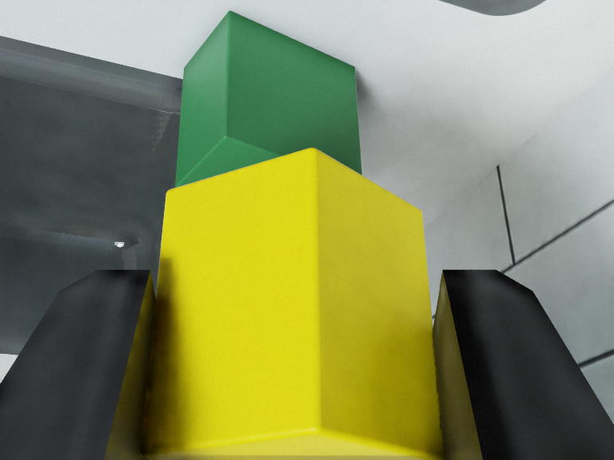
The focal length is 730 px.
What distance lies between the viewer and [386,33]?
0.613 feet

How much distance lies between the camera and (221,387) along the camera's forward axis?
3.58 inches

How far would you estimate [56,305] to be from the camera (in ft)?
0.31

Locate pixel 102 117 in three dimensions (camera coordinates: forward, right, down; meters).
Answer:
(0.317, -0.088, -0.049)

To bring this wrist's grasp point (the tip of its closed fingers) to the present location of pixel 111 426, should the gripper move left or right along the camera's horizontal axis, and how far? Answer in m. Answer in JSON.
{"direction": "left", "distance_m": 0.020}

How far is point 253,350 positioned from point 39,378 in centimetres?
2.5

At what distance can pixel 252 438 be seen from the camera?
8.6 centimetres

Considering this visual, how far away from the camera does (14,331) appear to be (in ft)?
1.25

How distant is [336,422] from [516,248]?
0.15 meters

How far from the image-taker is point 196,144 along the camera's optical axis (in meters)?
0.17

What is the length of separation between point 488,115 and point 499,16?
41 mm

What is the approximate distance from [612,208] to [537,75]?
1.66 inches

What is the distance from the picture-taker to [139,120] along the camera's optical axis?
31.9 cm

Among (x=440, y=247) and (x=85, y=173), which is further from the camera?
(x=85, y=173)

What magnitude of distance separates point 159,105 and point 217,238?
0.11 metres

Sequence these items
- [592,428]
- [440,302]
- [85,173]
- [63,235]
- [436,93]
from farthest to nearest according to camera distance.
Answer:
[63,235] > [85,173] > [436,93] > [440,302] > [592,428]

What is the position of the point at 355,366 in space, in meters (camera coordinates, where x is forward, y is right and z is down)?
(0.091, 0.006, 0.017)

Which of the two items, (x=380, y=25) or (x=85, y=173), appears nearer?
(x=380, y=25)

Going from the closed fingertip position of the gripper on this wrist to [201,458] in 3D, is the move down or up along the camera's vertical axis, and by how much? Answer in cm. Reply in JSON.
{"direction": "down", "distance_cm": 1.8}

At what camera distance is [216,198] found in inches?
4.15

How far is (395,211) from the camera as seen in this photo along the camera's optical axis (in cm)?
11.1

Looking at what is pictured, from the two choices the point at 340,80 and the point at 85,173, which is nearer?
the point at 340,80

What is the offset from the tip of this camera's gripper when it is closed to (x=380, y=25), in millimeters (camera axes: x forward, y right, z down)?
(76, 20, -63)

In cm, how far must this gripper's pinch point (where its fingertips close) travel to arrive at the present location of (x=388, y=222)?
1.8

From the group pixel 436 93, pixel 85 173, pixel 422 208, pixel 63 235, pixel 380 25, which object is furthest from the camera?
pixel 63 235

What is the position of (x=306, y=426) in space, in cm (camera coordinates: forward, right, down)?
(8.3, 0.0, 2.2)

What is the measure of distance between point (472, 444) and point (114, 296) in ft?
0.16
